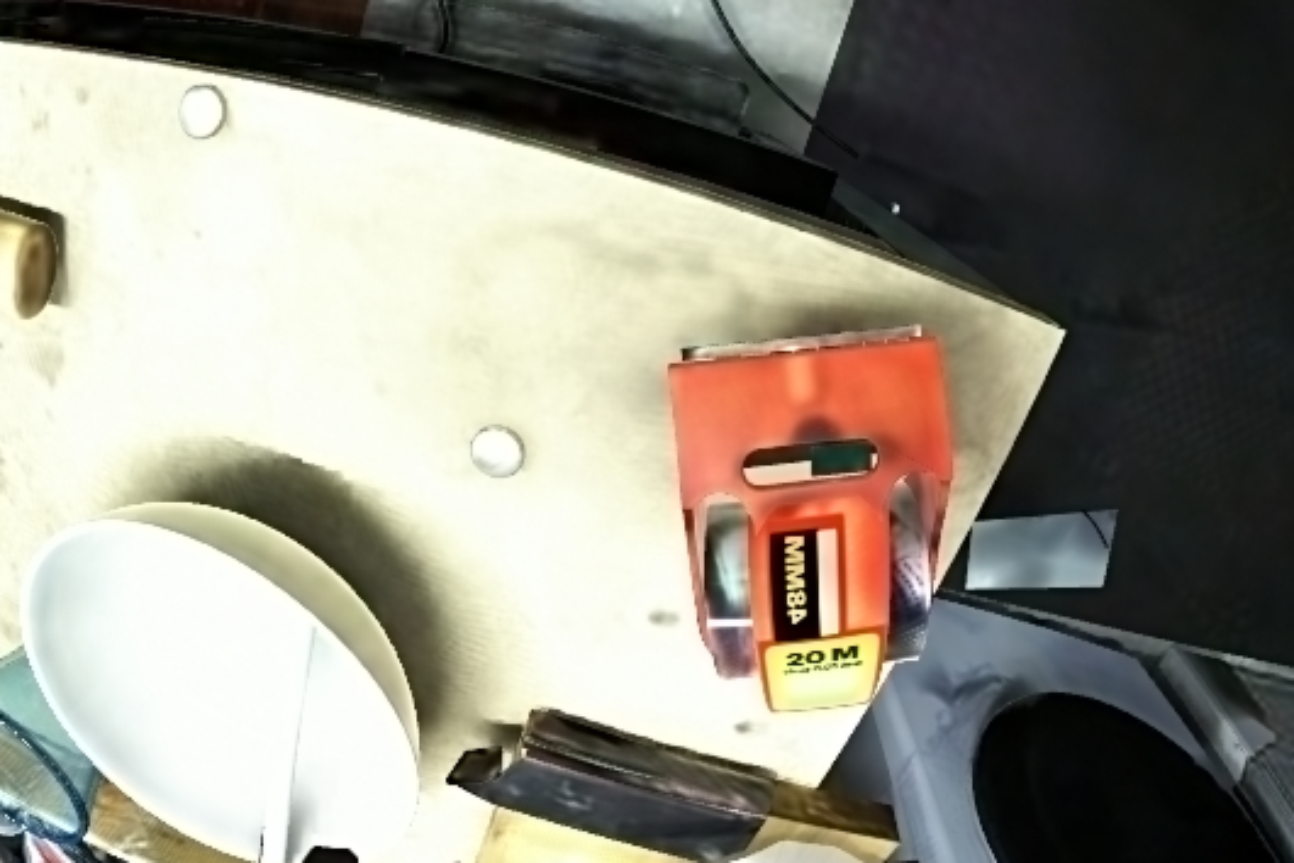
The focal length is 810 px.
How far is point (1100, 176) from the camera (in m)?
1.051
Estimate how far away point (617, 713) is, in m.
0.259
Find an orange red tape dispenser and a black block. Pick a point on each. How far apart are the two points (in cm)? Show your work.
Orange red tape dispenser: at (846, 591), depth ≈ 16.4 cm
Black block: at (722, 815), depth ≈ 24.8 cm
Gap across the image ≈ 9.6 cm
Depth gap = 24.8 − 16.4 = 8.4 cm
Distance = √(gap across the image² + depth gap²) = √(9.6² + 8.4²) = 12.8 cm
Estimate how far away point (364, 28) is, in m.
0.659
